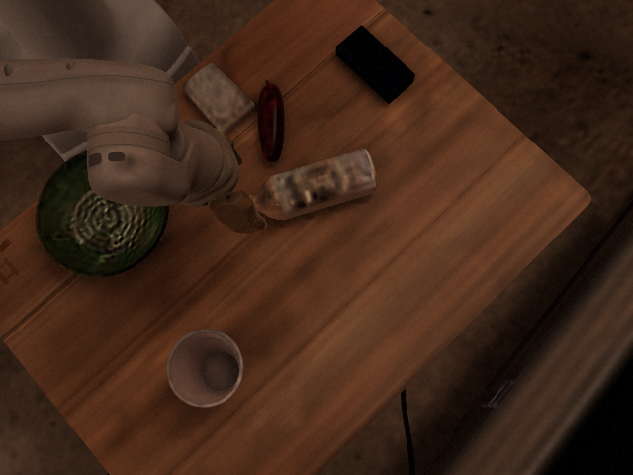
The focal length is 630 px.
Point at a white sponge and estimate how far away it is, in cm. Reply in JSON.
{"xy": [225, 101], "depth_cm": 101.0}
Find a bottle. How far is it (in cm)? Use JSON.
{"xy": [284, 190], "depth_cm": 92.8}
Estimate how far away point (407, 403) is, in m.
1.345
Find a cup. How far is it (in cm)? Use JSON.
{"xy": [206, 367], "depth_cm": 92.6}
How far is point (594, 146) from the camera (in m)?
1.475
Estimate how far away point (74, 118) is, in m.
0.553
